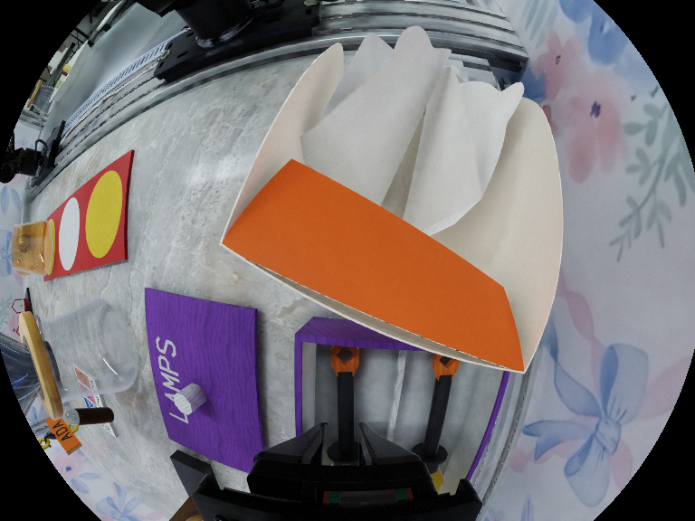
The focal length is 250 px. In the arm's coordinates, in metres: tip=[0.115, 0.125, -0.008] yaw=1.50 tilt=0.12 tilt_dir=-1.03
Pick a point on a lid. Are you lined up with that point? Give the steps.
Lid: pixel (197, 332)
Where the gripper would land: (342, 424)
Offset right in the picture ≈ -0.116 m
Offset up in the picture ≈ 0.062 m
Picture right, in the arm's axes = (cos(yaw), sin(yaw)) = (cos(1.50), sin(1.50)) = (0.071, 0.997)
Picture up, in the arm's axes = (-sin(yaw), cos(yaw)) = (-0.997, 0.071)
Move = offset right × picture right + offset up × picture up = -0.116 × (0.071, 0.997) + 0.062 × (-0.997, 0.071) = (-0.070, -0.111) m
Target = tip + move = (0.115, 0.125) + (-0.070, -0.111) = (0.045, 0.014) m
Distance to move = √((-0.070)² + (-0.111)²) = 0.131 m
Lined up (within 0.02 m)? 0.131 ≥ 0.02, so no
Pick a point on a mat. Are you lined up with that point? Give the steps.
Mat: pixel (95, 242)
Where the gripper would land: (342, 424)
Offset right in the picture ≈ -0.303 m
Offset up in the picture ≈ 0.142 m
Picture right, in the arm's axes = (cos(yaw), sin(yaw)) = (cos(1.50), sin(1.50)) = (0.071, 0.997)
Picture up, in the arm's axes = (-sin(yaw), cos(yaw)) = (-0.997, 0.071)
Move = offset right × picture right + offset up × picture up = -0.303 × (0.071, 0.997) + 0.142 × (-0.997, 0.071) = (-0.163, -0.292) m
Target = tip + move = (0.115, 0.125) + (-0.163, -0.292) = (-0.048, -0.167) m
Distance to move = √((-0.163)² + (-0.292)²) = 0.334 m
Lined up (within 0.02 m)? 0.334 ≥ 0.02, so no
